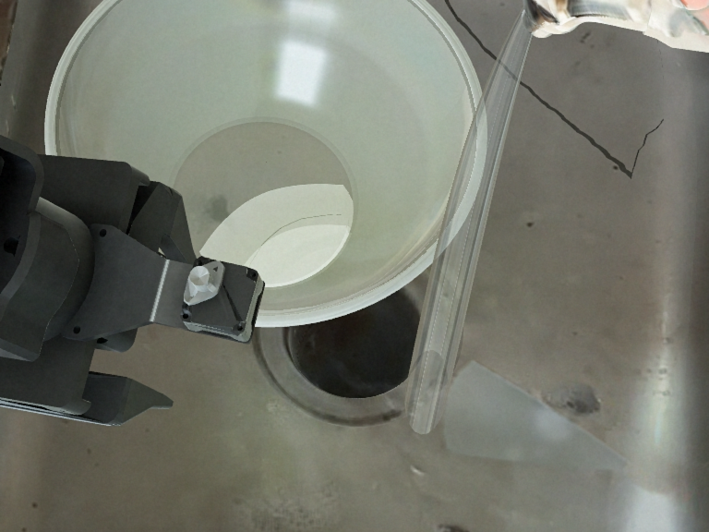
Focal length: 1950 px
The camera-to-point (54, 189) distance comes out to 797mm.
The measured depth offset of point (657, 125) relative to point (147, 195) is 367mm.
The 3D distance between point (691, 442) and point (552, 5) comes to 389mm.
